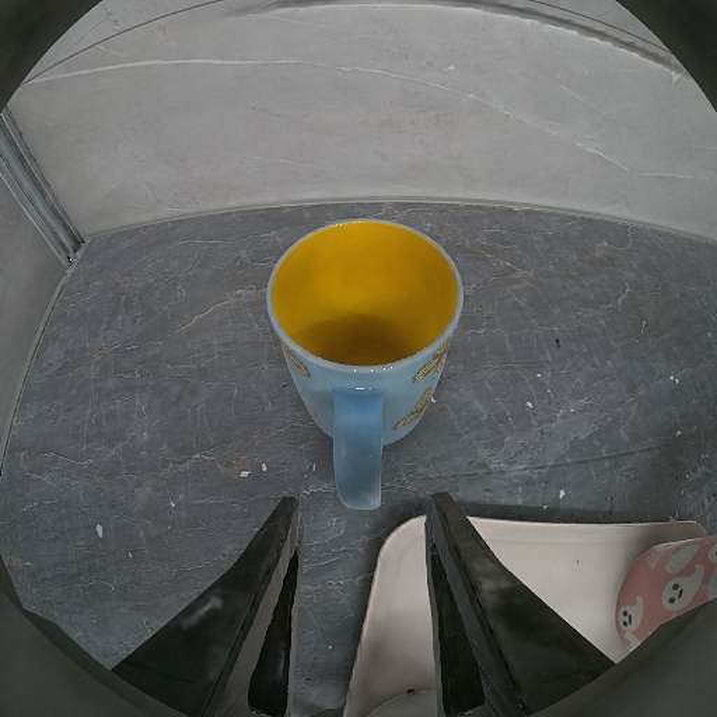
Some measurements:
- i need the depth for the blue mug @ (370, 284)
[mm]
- 216mm
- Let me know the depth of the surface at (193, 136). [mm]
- 306mm
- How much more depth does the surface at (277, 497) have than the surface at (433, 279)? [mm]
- 42mm
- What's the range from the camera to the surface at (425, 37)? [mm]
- 228mm
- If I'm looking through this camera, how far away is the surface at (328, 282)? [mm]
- 205mm
